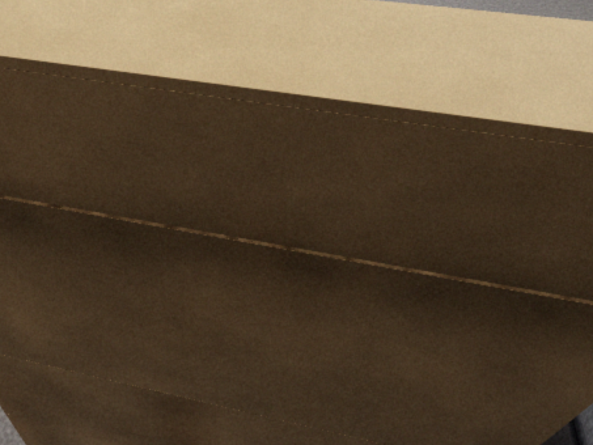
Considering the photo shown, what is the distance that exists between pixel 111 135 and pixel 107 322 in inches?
9.73

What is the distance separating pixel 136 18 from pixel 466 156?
0.692ft

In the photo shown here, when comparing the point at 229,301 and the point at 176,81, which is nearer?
the point at 176,81

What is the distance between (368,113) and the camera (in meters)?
0.30

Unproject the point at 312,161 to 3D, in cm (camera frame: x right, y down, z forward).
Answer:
(0.8, -3.7, 32.8)

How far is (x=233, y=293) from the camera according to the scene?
0.44 meters

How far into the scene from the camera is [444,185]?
333 millimetres

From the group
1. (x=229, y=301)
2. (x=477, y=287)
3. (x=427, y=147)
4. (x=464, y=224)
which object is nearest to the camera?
(x=427, y=147)

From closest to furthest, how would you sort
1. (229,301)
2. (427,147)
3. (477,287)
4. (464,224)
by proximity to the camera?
(427,147) → (464,224) → (477,287) → (229,301)

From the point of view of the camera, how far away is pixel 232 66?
0.30 m

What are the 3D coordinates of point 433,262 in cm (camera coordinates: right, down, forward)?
(8.7, 2.4, 38.8)

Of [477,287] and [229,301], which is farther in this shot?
[229,301]

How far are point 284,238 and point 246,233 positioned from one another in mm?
27

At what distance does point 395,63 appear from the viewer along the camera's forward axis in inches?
12.54

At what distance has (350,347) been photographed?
48.2cm

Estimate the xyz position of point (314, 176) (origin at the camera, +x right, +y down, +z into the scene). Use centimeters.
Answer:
(1.0, -2.9, 33.7)

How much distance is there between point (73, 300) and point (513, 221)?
1.197 ft

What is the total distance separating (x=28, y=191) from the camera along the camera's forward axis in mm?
379

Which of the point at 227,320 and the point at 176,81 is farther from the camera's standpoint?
the point at 227,320

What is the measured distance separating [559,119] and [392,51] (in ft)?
0.30

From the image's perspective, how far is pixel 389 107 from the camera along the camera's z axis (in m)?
0.29

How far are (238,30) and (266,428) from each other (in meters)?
0.47

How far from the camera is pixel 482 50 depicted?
1.101 ft
